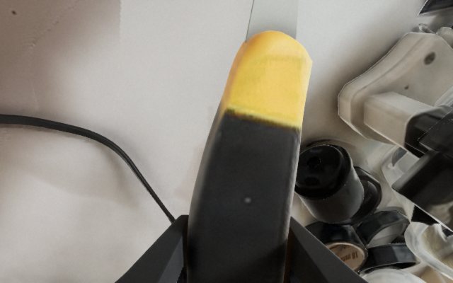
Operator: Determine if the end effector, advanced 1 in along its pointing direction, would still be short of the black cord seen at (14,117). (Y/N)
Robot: Y
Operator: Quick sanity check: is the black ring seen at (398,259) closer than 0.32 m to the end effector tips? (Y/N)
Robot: Y
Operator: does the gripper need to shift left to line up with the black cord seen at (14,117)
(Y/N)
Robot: Y
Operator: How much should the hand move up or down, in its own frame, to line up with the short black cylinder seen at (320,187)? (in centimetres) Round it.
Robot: The TCP, moving up or down in gripper coordinates to center on the short black cylinder seen at (320,187), needs to go 1 cm down.
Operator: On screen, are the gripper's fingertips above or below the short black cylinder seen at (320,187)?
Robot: In the photo, the gripper's fingertips are below the short black cylinder seen at (320,187).
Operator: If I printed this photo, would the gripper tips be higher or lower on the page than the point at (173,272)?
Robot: In the photo, the gripper tips appear higher than the point at (173,272).
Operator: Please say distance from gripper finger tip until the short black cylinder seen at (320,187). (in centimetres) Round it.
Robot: The separation between the fingertips and the short black cylinder seen at (320,187) measures 6 cm.
